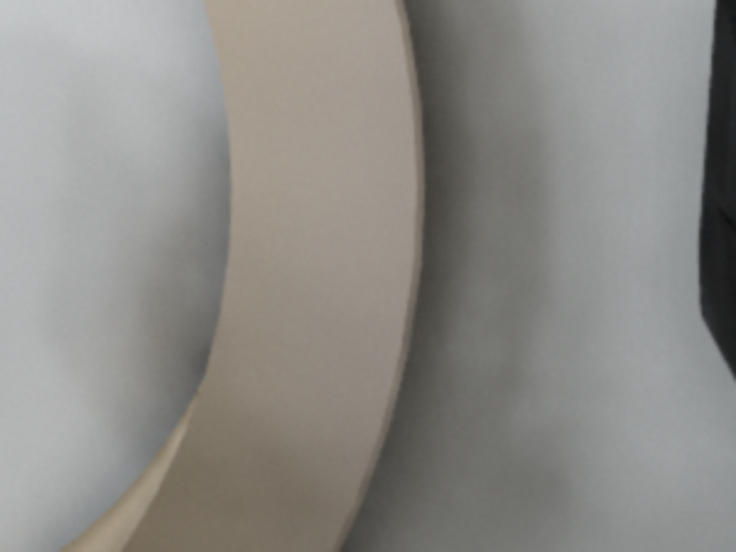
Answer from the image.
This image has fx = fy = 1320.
### Looking at the image, is point [23, 67] situated on the gripper's left or right? Return JSON.
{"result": "left"}

### How do I get my jaws over to point [670, 415]? Need all three directions. I need it in centimeters. No need to be exact. Return JSON. Use signs: + is left and up and forward.
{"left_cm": -3, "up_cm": -3, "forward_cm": 1}

